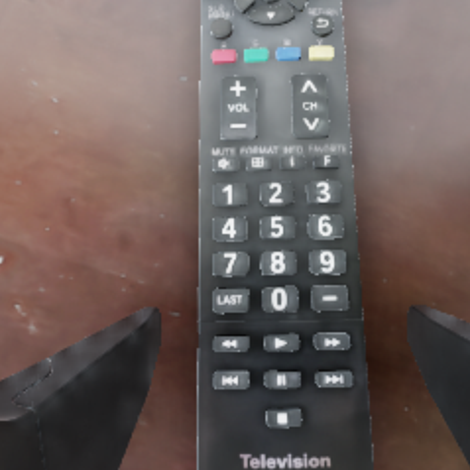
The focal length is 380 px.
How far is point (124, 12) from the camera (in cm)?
15.9
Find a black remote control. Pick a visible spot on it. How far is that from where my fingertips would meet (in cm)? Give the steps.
Where the fingertips would meet: at (283, 327), depth: about 10.6 cm
Black remote control: at (272, 319), depth: about 11.1 cm
Forward = object depth - fingertip depth = 11.1 - 10.6 = 0.5 cm
Right of the fingertips: about -0.3 cm
Down from the fingertips: about 0.0 cm
Distance = sqrt(forward^2 + right^2 + down^2) = sqrt(0.5^2 + (-0.3)^2 + 0.0^2) = 0.6 cm
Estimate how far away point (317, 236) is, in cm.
11.3
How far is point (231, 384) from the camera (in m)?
0.106
